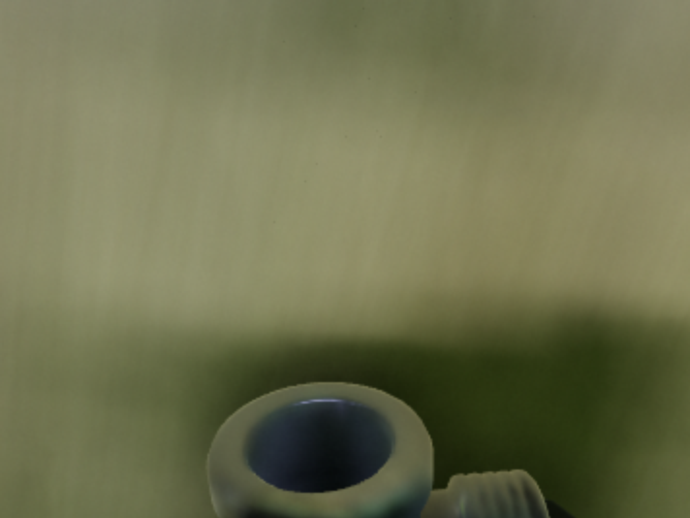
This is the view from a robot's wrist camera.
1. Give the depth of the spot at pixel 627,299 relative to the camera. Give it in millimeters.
118 millimeters.
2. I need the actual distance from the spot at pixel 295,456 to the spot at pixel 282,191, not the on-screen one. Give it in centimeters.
3.6 centimeters.
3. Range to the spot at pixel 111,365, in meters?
0.122 meters.
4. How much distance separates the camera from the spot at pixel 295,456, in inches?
4.1 inches.
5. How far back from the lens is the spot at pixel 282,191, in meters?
0.113 meters.
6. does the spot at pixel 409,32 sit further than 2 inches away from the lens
Yes.
